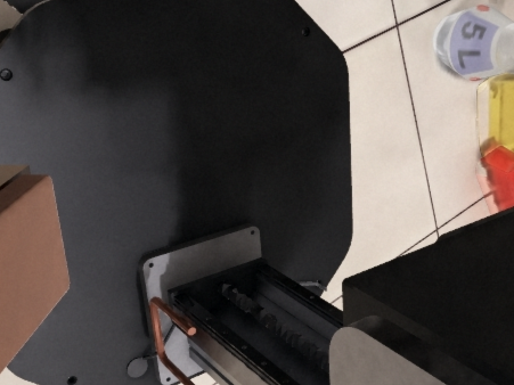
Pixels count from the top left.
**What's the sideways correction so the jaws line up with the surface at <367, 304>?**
right 2 mm

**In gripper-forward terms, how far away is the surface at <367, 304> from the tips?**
257 mm

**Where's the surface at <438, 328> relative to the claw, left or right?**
right

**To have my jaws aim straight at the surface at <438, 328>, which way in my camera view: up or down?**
down

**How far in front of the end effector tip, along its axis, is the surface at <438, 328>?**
222 mm

